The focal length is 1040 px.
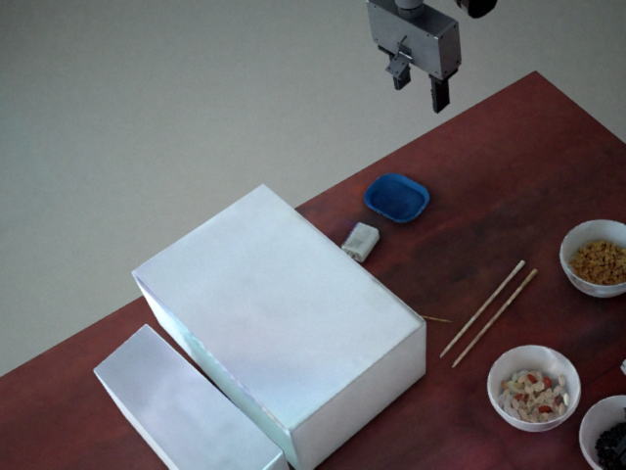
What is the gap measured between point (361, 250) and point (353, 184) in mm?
158

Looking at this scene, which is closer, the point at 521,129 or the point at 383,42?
the point at 383,42

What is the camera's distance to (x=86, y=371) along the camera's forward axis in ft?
5.142

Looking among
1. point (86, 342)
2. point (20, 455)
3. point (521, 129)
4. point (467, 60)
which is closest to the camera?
point (20, 455)

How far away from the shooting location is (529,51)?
290.6 cm

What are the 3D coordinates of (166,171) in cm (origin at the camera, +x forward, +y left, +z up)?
(282.9, 39.8, 17.2)

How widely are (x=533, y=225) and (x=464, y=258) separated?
123mm

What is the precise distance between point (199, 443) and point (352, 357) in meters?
0.225

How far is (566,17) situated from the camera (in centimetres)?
296.9

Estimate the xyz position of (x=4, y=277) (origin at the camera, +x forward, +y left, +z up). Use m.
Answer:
(2.683, 0.797, -0.110)

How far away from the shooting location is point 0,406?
5.090ft

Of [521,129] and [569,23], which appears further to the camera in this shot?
[569,23]

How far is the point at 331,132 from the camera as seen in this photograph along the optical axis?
111.32 inches

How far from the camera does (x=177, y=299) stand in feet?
4.783

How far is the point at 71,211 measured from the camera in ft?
9.154

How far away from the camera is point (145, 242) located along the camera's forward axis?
105.73 inches

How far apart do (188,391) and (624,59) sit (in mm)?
1910
